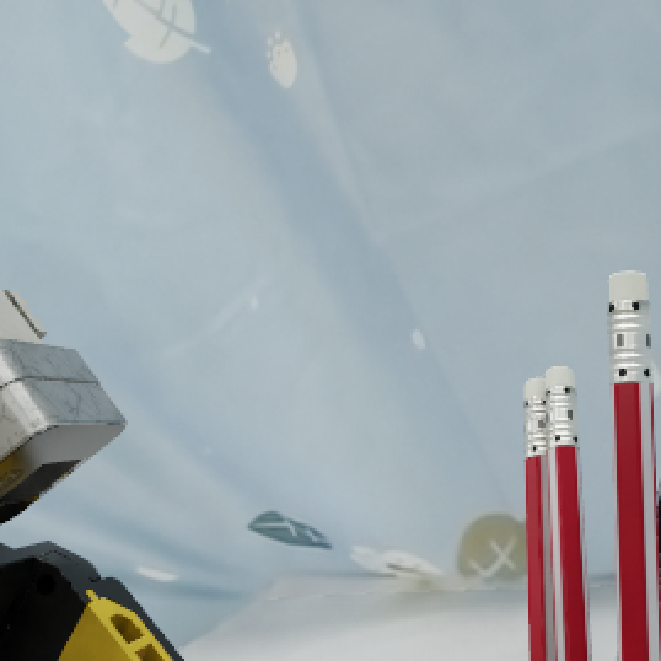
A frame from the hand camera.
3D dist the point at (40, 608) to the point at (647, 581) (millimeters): 198
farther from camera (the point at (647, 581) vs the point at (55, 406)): point at (55, 406)
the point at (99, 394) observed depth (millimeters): 228
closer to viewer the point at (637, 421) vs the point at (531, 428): point at (637, 421)
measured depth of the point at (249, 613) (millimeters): 617
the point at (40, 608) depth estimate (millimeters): 277
